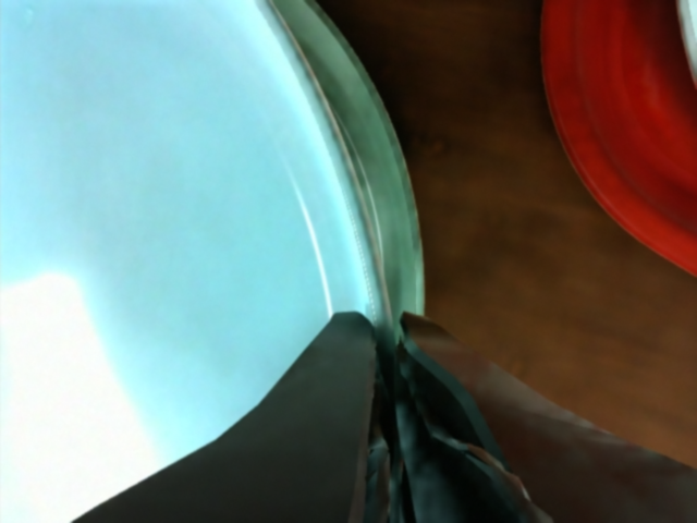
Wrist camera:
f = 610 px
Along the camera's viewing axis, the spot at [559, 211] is 13.4 cm out.
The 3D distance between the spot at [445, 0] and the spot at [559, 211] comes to 5.5 cm.
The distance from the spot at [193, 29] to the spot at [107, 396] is 5.9 cm.
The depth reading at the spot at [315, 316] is 8.6 cm.
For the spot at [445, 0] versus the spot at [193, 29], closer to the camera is the spot at [193, 29].
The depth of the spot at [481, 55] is 13.8 cm.
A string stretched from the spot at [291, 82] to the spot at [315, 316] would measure 3.2 cm.
